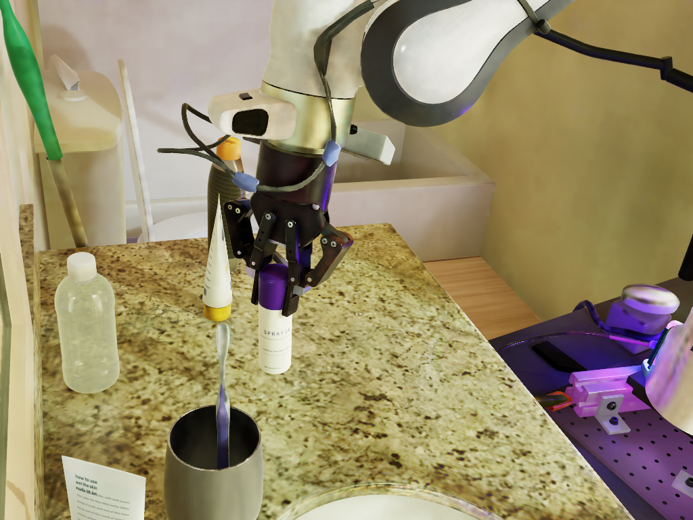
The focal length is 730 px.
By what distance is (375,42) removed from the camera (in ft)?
1.810

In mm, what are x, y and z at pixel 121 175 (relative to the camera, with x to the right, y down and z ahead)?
(-534, -202, 1731)

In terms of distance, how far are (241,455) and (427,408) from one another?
25.2 cm

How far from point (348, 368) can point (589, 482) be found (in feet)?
0.980

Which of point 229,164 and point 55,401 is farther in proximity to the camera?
point 229,164

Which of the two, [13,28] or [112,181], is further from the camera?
[112,181]

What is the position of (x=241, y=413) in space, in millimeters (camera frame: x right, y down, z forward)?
(-94, 137, 651)

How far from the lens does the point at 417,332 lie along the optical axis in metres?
0.969

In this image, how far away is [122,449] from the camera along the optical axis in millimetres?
741

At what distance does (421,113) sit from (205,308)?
1.571 feet

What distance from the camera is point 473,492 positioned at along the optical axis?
0.741 metres

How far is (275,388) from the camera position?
845 millimetres

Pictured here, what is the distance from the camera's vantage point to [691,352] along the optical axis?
0.905m

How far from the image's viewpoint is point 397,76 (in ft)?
1.793

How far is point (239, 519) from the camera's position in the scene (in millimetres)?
624

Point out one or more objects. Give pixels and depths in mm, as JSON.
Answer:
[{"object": "clear bottle", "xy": [93, 351], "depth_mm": 772}, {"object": "white cylindrical container", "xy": [273, 348], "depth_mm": 763}, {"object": "green handled pole", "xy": [22, 62], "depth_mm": 904}, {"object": "white lotion tube", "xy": [219, 285], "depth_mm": 910}]

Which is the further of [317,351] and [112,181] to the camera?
[112,181]

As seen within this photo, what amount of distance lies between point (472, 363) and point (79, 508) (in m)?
0.552
